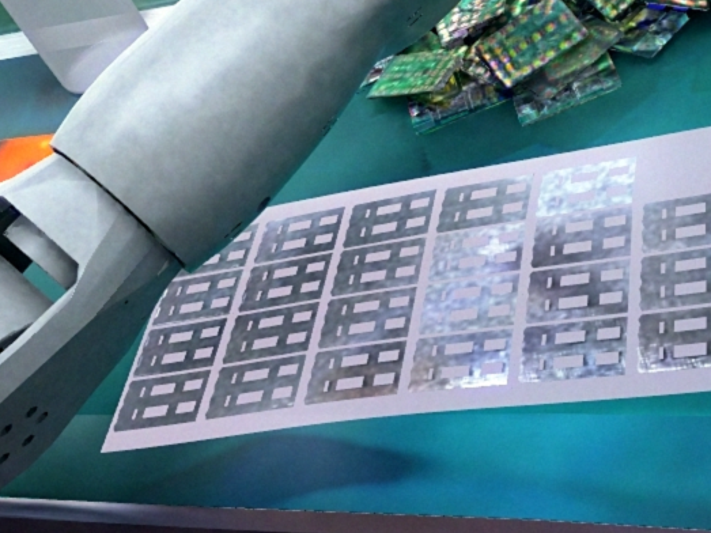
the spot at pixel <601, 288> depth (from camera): 671 millimeters
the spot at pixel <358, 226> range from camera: 794 millimeters
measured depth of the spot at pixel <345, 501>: 649 millimeters
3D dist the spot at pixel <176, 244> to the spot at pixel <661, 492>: 260 millimeters
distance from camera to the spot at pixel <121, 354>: 681 millimeters
